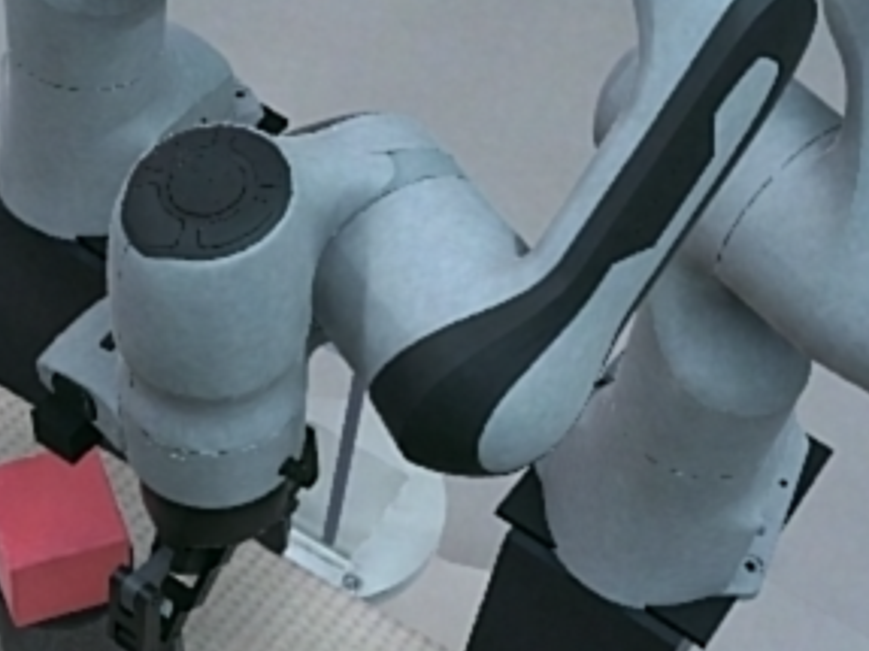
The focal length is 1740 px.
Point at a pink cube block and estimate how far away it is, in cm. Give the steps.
Position in the image: (80, 534)
Edge pixels: (31, 454), (76, 611)
Apparent size = sqrt((76 - 31)^2 + (611 - 454)^2) = 163 px
Actual size ≈ 9.4 cm
Depth = focal length * actual size / apparent size = 1740 * 9.4 / 163 = 100.3 cm
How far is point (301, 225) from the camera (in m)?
0.711
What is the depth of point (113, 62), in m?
1.181
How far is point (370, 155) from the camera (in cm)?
75.4
